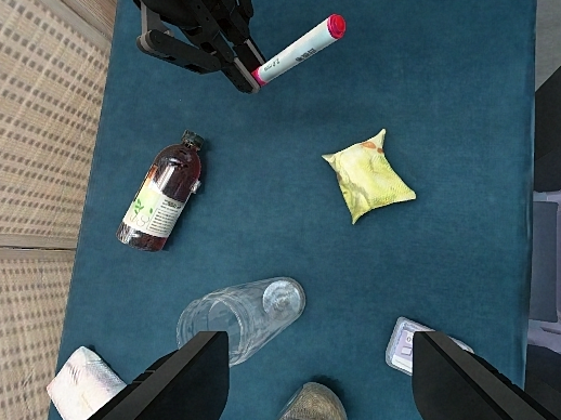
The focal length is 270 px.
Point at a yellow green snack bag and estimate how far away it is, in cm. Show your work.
Position in the image: (362, 187)
Opposite edges: (354, 144), (382, 205)
Span in the image = sqrt((382 - 354)**2 + (205 - 144)**2) = 67 px
Physical span ~ 9.1 cm
Distance = focal length * physical span / span in the image = 270 * 9.1 / 67 = 36.7 cm
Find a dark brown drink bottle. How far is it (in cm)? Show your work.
Position in the image: (175, 168)
Opposite edges: (137, 248), (192, 143)
Span in the image = sqrt((192 - 137)**2 + (248 - 143)**2) = 119 px
Physical span ~ 17.6 cm
Distance = focal length * physical span / span in the image = 270 * 17.6 / 119 = 39.9 cm
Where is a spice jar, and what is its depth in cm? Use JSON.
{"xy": [317, 407], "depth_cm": 30.5}
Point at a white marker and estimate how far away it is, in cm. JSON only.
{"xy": [331, 27], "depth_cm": 19.3}
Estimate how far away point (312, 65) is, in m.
0.422
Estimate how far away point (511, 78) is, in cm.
36.2
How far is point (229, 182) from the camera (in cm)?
43.0
